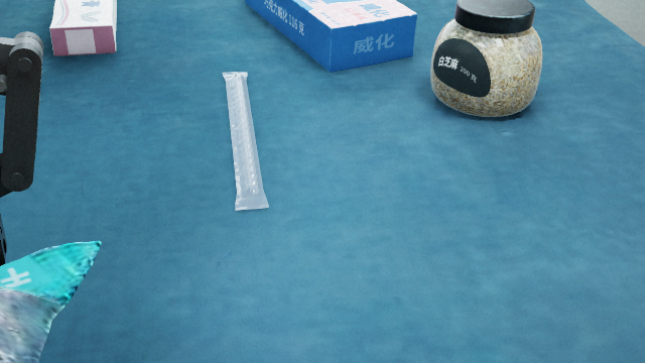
### Looking at this photo, what's the depth of the spot at pixel column 278, row 17, in millimetres? Spell it out.
eight hundred twenty-seven millimetres

### In three-dimensional space, how far apart are the jar at column 457, row 71 and the spot at pixel column 28, row 169, in millimetres? Spell it out.
four hundred twenty-seven millimetres

### Tell which is farther away: the spot at pixel column 311, row 31 or the jar at column 457, row 71.
the spot at pixel column 311, row 31

### From the camera's point of view, which is nearer: the spot at pixel column 28, row 169 or the spot at pixel column 266, row 12?
the spot at pixel column 28, row 169

### What's the z-distance of the spot at pixel column 31, row 161 from the camera, in millimetres? Spell it out.
three hundred eight millimetres

